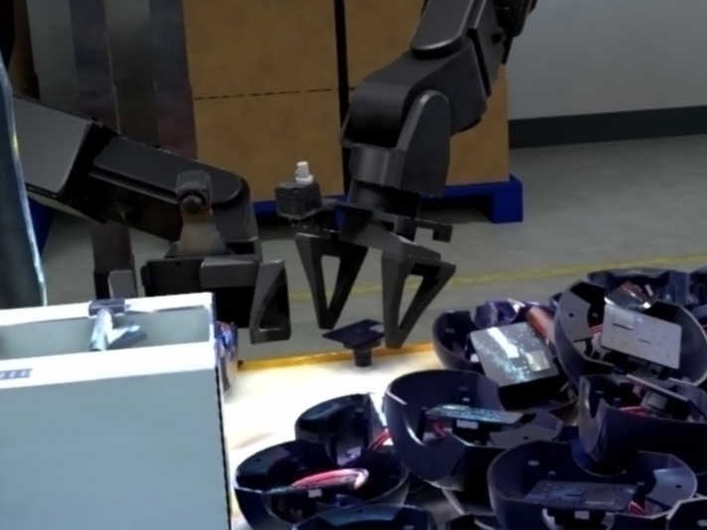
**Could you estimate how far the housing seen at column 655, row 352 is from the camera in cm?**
83.5 cm

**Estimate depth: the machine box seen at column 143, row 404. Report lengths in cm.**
65.2 cm

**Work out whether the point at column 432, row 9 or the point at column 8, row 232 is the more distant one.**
the point at column 432, row 9

